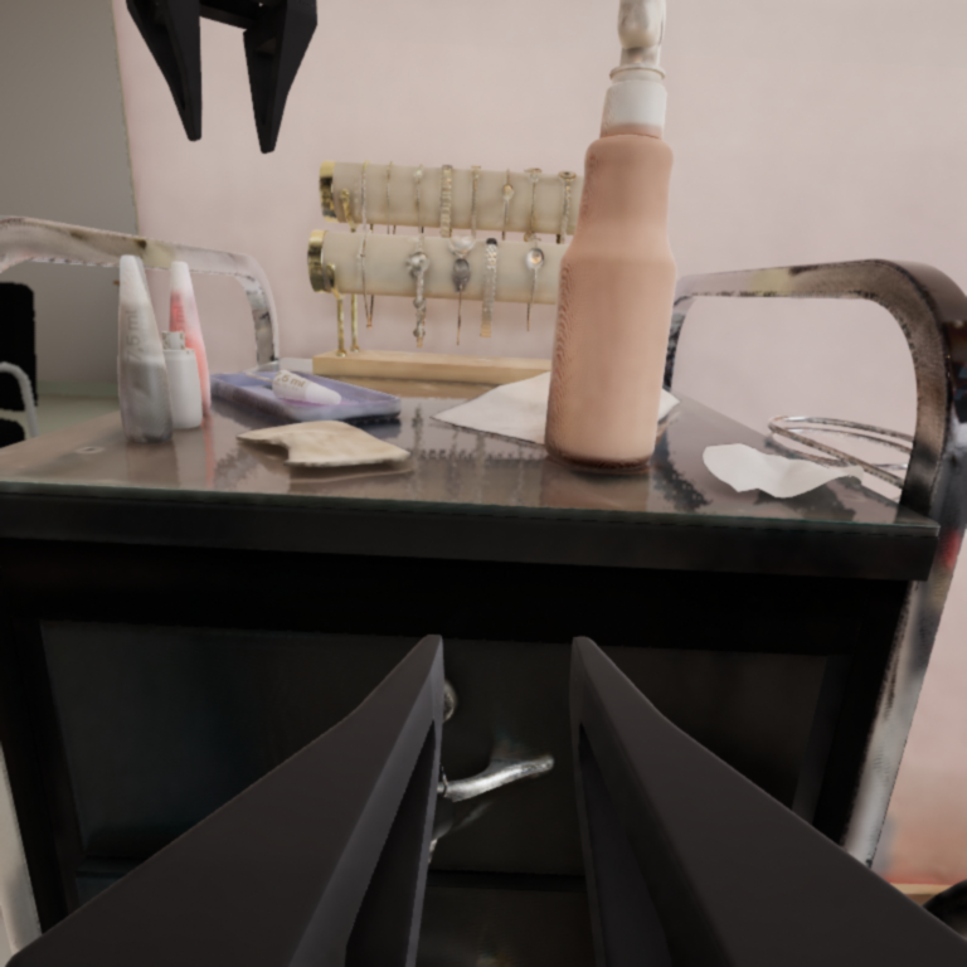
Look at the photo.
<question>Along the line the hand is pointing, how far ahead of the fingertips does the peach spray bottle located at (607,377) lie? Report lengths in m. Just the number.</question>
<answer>0.195</answer>
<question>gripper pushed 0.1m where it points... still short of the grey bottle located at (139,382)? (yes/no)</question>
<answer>Yes</answer>
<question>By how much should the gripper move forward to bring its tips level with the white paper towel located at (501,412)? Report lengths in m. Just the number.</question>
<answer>0.298</answer>
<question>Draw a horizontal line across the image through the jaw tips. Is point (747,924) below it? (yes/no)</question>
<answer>Yes</answer>
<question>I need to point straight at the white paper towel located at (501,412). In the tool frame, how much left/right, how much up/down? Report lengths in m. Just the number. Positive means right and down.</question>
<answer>(-0.003, 0.053)</answer>
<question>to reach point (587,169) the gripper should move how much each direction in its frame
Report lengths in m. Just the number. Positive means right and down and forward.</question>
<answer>(0.035, -0.086, 0.231)</answer>
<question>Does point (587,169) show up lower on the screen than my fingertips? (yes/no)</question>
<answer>No</answer>
